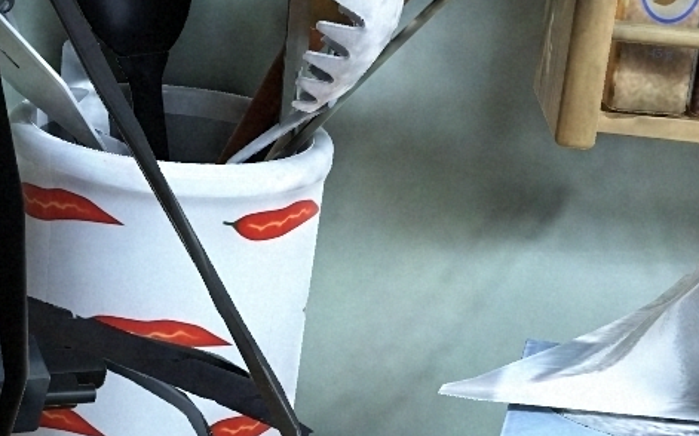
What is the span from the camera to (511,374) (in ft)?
2.243

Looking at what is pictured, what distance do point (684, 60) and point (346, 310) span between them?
0.218m

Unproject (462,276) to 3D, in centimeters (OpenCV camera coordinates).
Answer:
(5.6, 2.9, 91.1)

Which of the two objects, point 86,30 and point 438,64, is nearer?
point 86,30

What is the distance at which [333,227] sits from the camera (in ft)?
2.962

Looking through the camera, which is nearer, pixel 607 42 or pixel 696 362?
pixel 696 362

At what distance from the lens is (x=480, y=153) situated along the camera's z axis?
891mm

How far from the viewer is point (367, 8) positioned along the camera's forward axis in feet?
2.287

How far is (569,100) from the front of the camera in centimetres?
78.3

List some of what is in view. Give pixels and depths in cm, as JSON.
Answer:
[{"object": "wooden spice rack", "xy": [567, 14], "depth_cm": 79.0}, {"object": "pasta server", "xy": [353, 58], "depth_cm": 71.0}]

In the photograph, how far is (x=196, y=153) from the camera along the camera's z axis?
0.878 m

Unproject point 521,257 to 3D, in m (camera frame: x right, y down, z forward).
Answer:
(0.085, 0.019, 0.908)

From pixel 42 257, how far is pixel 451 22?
0.753ft

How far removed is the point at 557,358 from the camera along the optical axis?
27.75 inches

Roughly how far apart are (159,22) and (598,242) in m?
0.242

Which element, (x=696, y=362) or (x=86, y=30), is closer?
(x=86, y=30)

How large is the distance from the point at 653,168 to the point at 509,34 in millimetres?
98

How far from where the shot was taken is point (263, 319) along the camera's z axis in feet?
2.589
